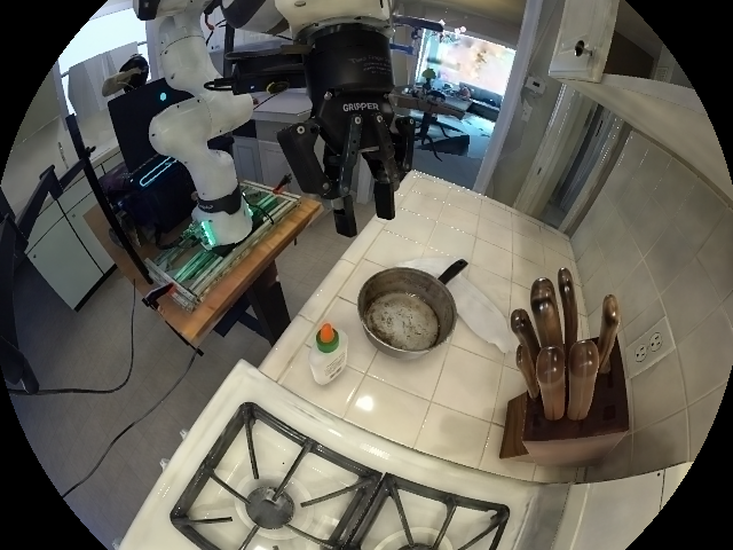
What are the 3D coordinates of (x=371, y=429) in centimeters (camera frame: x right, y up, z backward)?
(0.7, -22.0, -32.7)

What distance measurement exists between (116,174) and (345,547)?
1134 millimetres

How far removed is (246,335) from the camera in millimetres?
1350

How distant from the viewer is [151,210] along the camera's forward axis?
60.6 cm

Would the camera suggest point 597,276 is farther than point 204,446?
Yes

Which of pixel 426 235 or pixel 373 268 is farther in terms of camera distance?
pixel 426 235

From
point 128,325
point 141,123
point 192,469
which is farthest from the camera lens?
point 128,325

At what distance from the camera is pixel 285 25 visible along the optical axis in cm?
17.6

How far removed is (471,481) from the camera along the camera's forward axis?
0.921 feet

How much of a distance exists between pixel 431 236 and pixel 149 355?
1.68m

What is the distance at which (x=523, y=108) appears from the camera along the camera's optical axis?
45.78 inches

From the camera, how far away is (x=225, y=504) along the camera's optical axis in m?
0.24

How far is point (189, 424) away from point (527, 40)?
2774 mm

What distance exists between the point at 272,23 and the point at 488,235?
2.171ft

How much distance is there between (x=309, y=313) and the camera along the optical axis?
1.455 feet

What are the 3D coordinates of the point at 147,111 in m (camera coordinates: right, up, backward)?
(-0.647, 0.482, -0.461)

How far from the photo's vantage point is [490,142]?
55.13 inches
